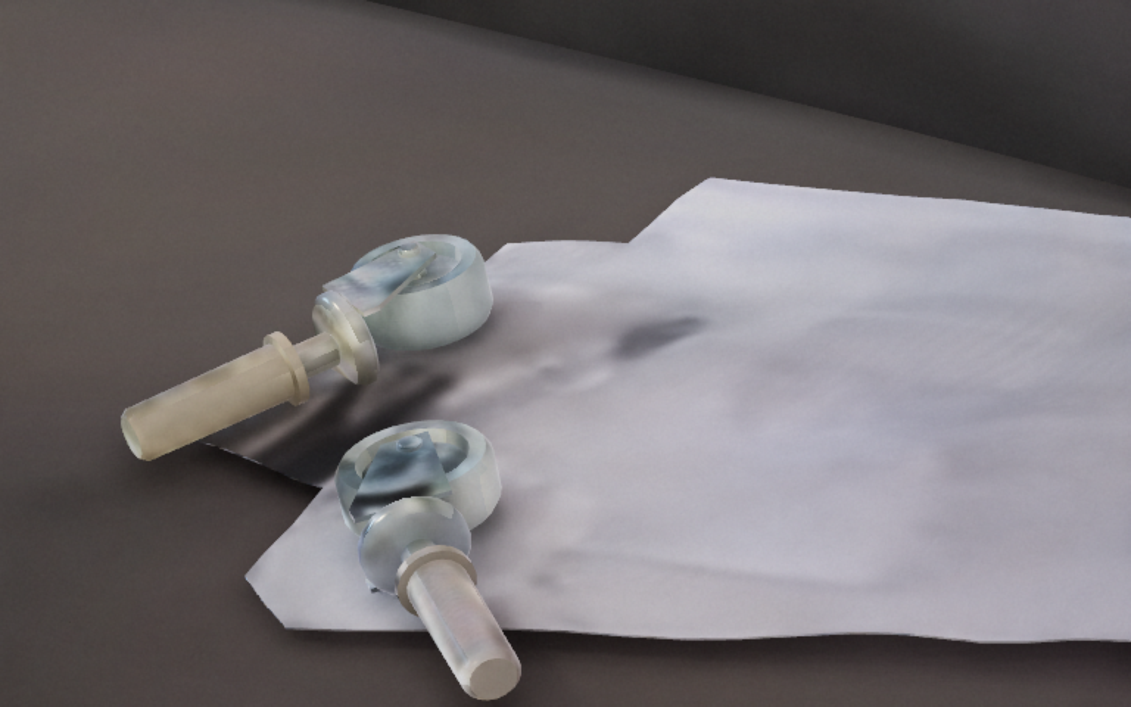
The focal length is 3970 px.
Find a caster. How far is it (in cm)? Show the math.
Pixel: (435, 285)
Endpoints: (125, 440), (484, 260)
Size in the image = sqrt((484 - 125)^2 + (440 - 260)^2) = 402 px
True size ≈ 11.2 cm
Depth = focal length * true size / size in the image = 3970 * 11.2 / 402 = 110.6 cm
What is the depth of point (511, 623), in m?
0.945
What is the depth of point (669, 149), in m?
1.226
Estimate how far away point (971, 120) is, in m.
1.239
